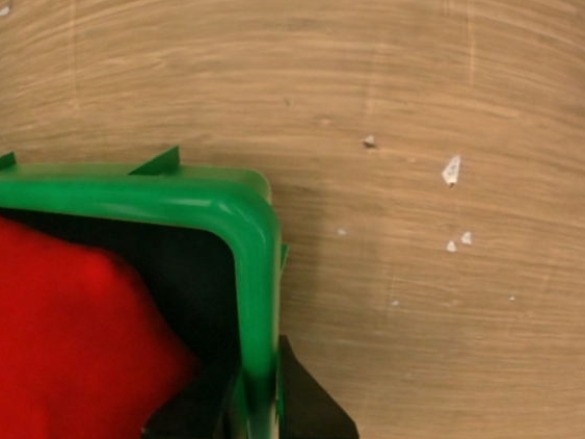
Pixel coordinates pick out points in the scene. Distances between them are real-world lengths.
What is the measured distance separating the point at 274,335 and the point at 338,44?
13.7 cm

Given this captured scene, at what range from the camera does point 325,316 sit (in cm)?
22.0

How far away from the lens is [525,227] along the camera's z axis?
0.549ft

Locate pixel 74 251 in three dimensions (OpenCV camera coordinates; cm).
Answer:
(-7.3, 0.9, 9.7)

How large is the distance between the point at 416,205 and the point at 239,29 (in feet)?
0.437

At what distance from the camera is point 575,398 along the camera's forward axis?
20.8 cm

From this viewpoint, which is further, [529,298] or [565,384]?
[565,384]

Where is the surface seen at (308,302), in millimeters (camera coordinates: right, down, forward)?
(10, 54, 218)

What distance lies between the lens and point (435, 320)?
20.4 centimetres

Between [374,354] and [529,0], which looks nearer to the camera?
[529,0]

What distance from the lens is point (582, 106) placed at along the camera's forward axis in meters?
0.133

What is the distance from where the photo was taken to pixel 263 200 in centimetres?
9.5

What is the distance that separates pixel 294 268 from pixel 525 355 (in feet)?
0.627

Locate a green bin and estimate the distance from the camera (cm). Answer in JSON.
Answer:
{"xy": [243, 198], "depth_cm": 9.0}

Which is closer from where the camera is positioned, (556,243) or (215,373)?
(215,373)

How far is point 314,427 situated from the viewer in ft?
0.276

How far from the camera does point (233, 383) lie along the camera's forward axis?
0.106 m

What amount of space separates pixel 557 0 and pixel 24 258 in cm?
26.6
